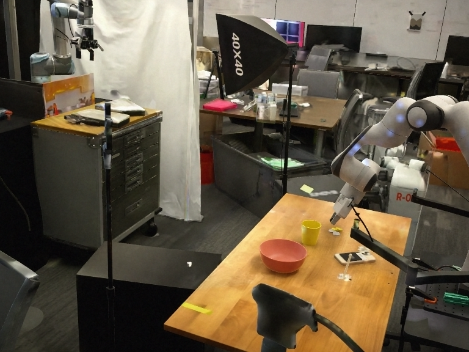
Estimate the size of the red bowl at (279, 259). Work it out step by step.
True span: about 16.9 cm
Edges: (260, 256), (306, 256)
Apparent span = 306 - 260 = 46 px
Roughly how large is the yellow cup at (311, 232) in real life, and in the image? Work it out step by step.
True span: about 10.6 cm
Edges: (311, 220), (311, 246)
Apparent span = 246 - 220 = 26 px
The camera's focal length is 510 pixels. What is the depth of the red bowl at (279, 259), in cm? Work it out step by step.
Depth = focal length * true span / apparent span = 510 * 16.9 / 46 = 187.4 cm
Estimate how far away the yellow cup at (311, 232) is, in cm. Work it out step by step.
Depth = focal length * true span / apparent span = 510 * 10.6 / 26 = 207.9 cm
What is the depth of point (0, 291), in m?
1.133
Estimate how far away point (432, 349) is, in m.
2.646
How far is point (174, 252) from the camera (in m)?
2.418
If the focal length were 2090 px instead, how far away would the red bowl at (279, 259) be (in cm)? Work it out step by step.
Depth = focal length * true span / apparent span = 2090 * 16.9 / 46 = 767.8 cm
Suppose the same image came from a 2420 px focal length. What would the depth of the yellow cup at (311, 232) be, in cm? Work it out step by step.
Depth = focal length * true span / apparent span = 2420 * 10.6 / 26 = 986.6 cm
